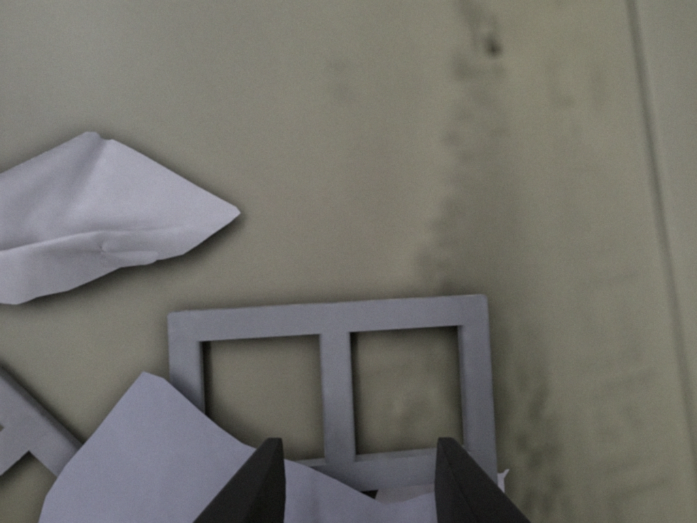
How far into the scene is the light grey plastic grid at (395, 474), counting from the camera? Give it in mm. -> Around 145 mm.
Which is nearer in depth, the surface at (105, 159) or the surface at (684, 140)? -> The surface at (105, 159), it seems.
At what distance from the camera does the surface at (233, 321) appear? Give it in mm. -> Maybe 141 mm.
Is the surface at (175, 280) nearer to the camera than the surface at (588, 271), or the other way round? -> Should be the surface at (175, 280).
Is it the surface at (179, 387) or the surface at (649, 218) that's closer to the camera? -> It's the surface at (179, 387).
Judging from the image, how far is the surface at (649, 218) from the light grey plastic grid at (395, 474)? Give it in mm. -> Around 115 mm.
